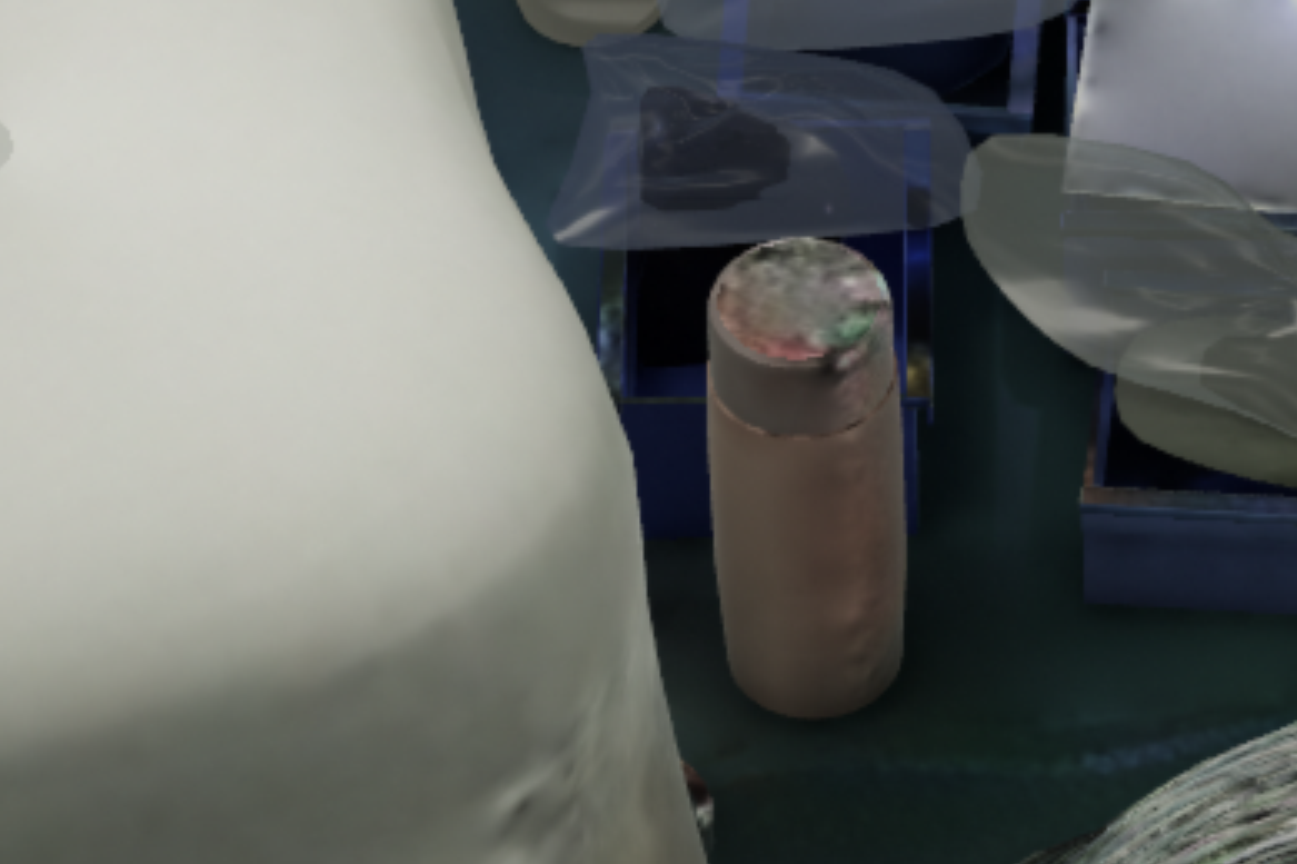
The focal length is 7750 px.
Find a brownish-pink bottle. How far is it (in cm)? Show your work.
Pixel: (815, 652)
Edges: (714, 540), (906, 533)
Apparent span = √((906 - 714)² + (540 - 533)²) = 192 px
Real span ≈ 7.0 cm
Distance from the camera = focal length · real span / apparent span = 7750 · 7.0 / 192 = 282.6 cm
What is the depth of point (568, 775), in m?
2.483
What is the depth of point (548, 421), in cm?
243.2
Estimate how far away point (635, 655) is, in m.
2.517
